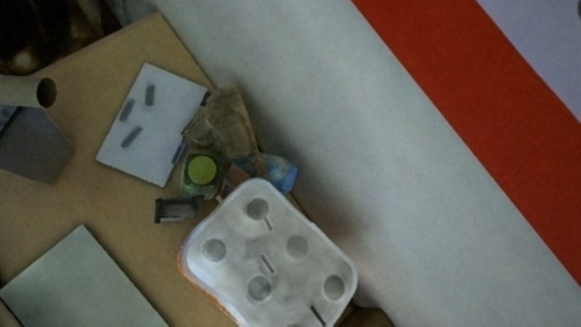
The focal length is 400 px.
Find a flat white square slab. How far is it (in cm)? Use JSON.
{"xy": [156, 129], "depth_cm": 106.1}
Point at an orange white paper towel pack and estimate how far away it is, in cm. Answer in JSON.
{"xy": [244, 269], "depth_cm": 73.8}
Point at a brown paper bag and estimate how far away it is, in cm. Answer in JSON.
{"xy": [219, 123], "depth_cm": 91.5}
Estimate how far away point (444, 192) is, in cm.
52.9
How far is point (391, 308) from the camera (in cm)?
93.7
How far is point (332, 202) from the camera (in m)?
0.876
